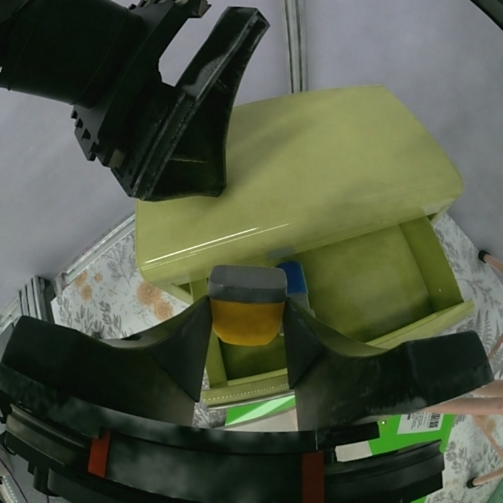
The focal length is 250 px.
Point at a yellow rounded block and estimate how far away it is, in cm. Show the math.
Pixel: (228, 314)
Opposite edges: (212, 320), (280, 324)
Size in pixels = √((280 − 212)² + (324 − 320)²) = 68 px
Actual size ≈ 4.1 cm
Depth = focal length × actual size ÷ size in pixels = 250 × 4.1 ÷ 68 = 15.1 cm
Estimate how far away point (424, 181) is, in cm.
15.6
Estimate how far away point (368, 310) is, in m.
0.223
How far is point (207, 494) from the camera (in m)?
0.019
